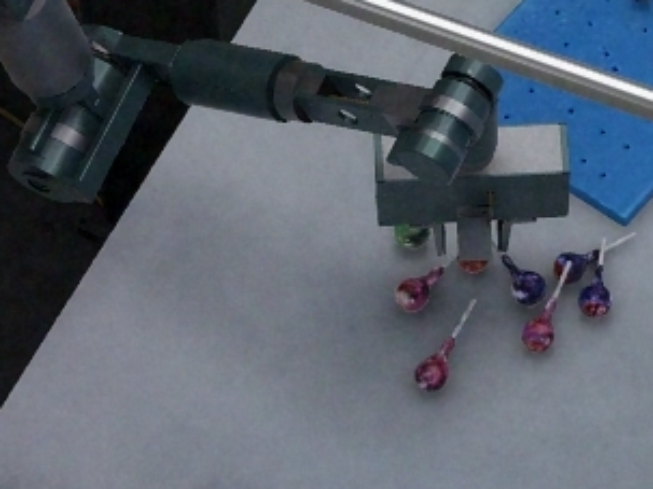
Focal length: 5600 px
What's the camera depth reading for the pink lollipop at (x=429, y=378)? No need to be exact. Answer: Somewhere near 4.5 m.
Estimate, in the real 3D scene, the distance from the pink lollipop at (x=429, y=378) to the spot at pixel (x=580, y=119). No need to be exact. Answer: Estimated: 0.3 m.
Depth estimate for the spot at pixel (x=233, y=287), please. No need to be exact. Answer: The camera is 4.5 m from the spot at pixel (x=233, y=287).
